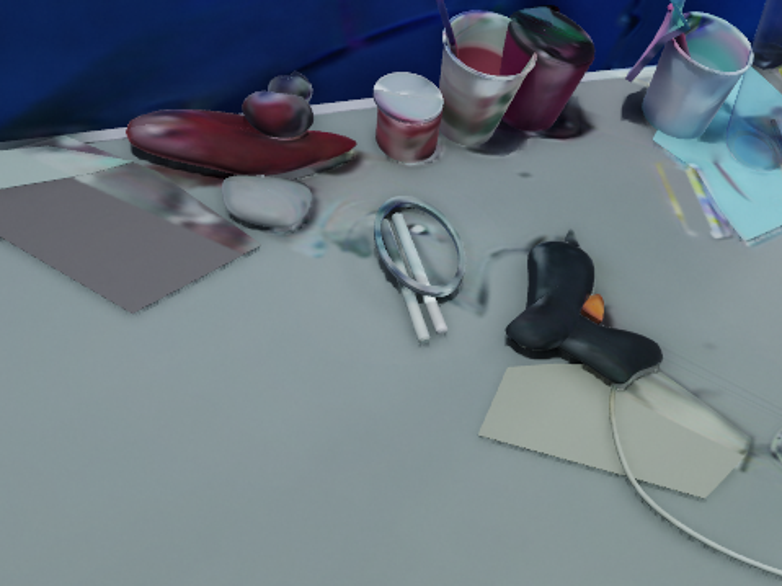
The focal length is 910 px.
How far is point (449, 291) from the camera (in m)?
0.637
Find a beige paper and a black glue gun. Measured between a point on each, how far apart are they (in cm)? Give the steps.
Beige paper: at (663, 430), depth ≈ 62.9 cm
Black glue gun: at (619, 355), depth ≈ 63.5 cm
Gap in the image plane ≈ 6.0 cm
Depth gap = 63.5 - 62.9 = 0.6 cm
Total distance = √(gap in the image plane² + depth gap²) = √(6.0² + 0.6²) = 6.0 cm
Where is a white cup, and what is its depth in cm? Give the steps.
Pixel: (475, 41)
Opposite edges: (483, 143), (492, 11)
Size in pixels = √((492 - 483)² + (143 - 11)²) = 132 px
Physical size ≈ 10.0 cm
Depth = focal length × physical size / size in pixels = 910 × 10.0 / 132 = 68.9 cm
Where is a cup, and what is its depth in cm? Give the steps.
Pixel: (683, 93)
Opposite edges: (662, 132), (726, 21)
Size in pixels = √((726 - 662)² + (132 - 21)²) = 128 px
Physical size ≈ 10.5 cm
Depth = focal length × physical size / size in pixels = 910 × 10.5 / 128 = 74.6 cm
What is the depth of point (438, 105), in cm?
67.9
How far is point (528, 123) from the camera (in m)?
0.745
